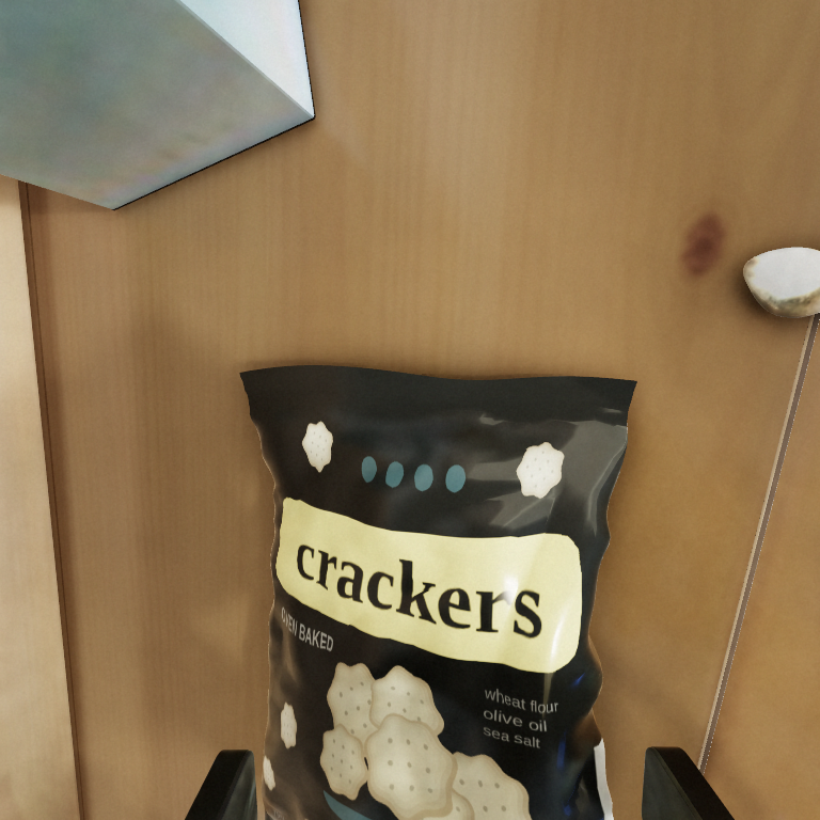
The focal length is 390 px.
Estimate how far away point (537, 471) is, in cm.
9.9
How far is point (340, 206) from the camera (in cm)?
12.8
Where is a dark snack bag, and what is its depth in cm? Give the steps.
Position in the image: (413, 490)
Edges: (273, 592), (595, 592)
Span in the image = 595 − 273 = 322 px
Physical span ≈ 8.9 cm
Depth = focal length × physical span ÷ span in the image = 390 × 8.9 ÷ 322 = 10.8 cm
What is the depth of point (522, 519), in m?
0.094
